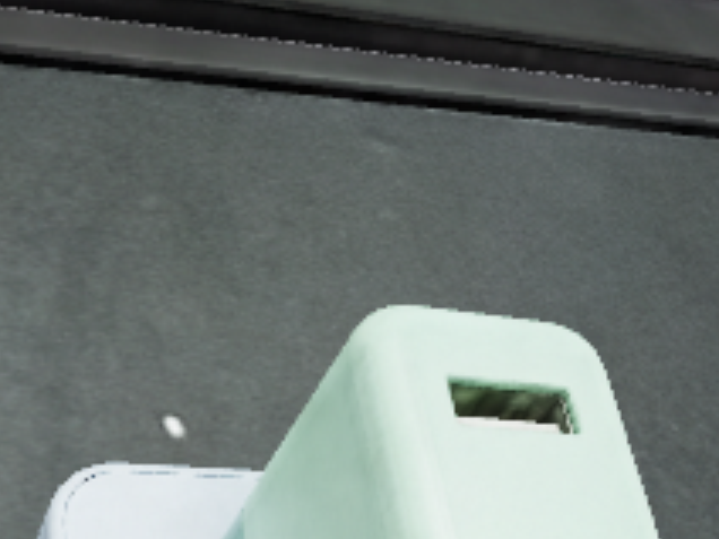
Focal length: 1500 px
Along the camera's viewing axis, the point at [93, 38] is 244 mm out.
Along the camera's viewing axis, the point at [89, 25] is 245 mm out.
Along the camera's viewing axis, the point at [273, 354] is 221 mm out.
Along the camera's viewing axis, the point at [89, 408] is 203 mm out.
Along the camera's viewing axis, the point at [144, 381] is 209 mm out.
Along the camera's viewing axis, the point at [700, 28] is 318 mm out.
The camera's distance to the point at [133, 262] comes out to 221 mm.
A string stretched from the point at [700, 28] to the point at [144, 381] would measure 164 mm.
